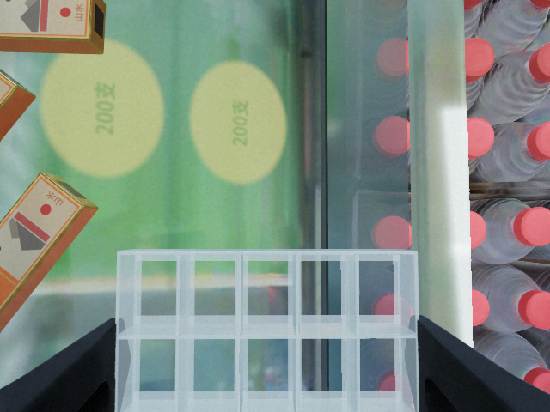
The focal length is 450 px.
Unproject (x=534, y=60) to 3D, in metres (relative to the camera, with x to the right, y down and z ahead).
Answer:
(0.212, -0.119, 0.370)

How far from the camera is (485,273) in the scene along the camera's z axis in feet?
1.425

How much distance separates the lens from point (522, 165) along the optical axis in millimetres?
392

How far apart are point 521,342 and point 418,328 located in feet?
1.236

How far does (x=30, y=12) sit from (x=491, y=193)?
35.0 centimetres

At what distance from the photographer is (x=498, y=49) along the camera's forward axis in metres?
0.437

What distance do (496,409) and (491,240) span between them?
373 millimetres

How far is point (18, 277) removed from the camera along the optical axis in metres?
0.133

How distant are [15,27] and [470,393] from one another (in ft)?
0.506

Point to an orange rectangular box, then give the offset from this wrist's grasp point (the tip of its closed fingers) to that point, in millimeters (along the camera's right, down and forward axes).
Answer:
[44,207], offset (-67, -32, 21)

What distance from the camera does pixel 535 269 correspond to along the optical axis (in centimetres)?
44.9

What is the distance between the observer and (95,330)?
0.100 metres

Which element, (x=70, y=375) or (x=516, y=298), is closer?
(x=70, y=375)

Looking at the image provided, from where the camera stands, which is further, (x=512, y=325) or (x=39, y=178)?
(x=512, y=325)

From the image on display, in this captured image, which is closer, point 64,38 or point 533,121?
point 64,38

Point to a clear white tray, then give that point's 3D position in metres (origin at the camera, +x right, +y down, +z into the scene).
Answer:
[129,269], at (-0.036, 0.016, 0.112)

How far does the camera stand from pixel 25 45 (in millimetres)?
142

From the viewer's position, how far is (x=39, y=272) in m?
0.137

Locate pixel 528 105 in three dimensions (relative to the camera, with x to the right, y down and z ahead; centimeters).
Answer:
(23.2, -9.2, 41.3)
